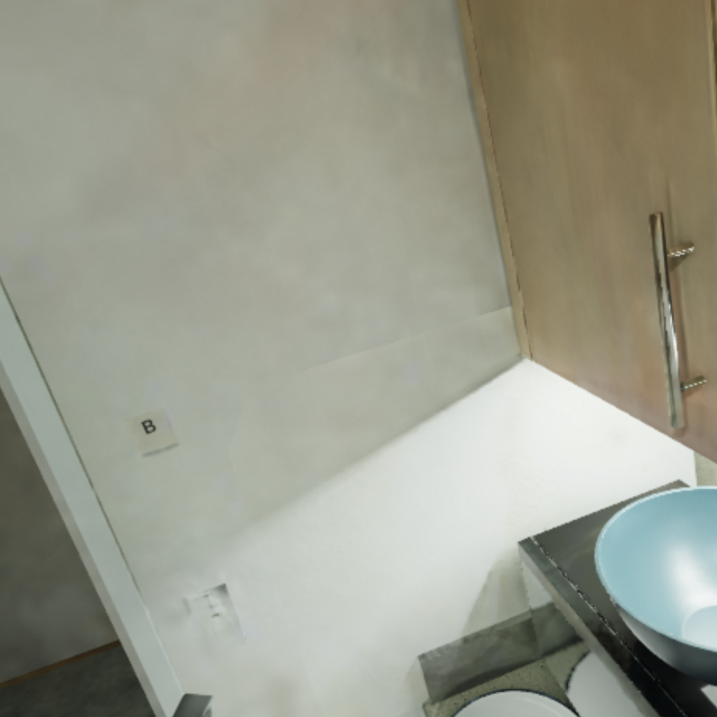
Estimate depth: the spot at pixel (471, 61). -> 81.9 centimeters
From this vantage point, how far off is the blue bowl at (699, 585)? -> 79.8 centimeters
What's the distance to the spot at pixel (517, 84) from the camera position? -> 71.6 centimeters
